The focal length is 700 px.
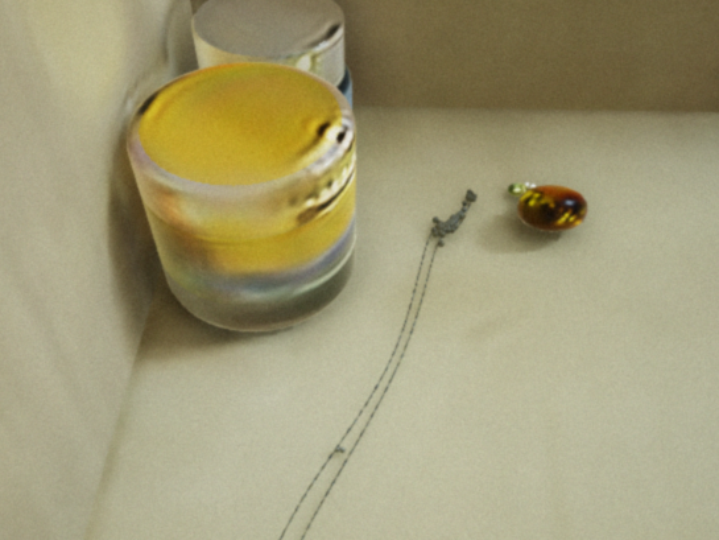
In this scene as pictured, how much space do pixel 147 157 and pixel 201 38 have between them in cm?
6.3

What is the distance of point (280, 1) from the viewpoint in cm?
24.5

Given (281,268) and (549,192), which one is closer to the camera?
(281,268)

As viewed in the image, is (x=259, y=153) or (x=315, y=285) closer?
(x=259, y=153)

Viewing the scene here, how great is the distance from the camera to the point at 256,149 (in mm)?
187

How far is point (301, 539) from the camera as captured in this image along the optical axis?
0.564ft

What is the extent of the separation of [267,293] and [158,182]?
0.04 metres

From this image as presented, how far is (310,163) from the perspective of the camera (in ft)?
0.60

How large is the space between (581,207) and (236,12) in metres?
0.14

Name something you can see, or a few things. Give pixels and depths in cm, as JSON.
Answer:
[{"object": "brown stone earring", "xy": [563, 211], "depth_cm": 23.3}, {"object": "dark grey necklace", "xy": [439, 226], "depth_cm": 24.5}, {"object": "yellow jar", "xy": [293, 273], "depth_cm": 20.0}]

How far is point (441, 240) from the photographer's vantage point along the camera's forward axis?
240 millimetres

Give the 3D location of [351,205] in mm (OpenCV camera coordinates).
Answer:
(-2, -19, 207)

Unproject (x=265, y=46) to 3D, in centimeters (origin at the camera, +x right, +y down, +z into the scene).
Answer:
(-3.0, -7.2, 22.5)

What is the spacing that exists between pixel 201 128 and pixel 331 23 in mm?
70

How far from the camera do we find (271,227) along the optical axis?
18.4 centimetres

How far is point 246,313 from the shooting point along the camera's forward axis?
0.21 meters

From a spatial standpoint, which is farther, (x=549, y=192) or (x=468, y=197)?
(x=468, y=197)

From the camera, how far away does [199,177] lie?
17.9 centimetres
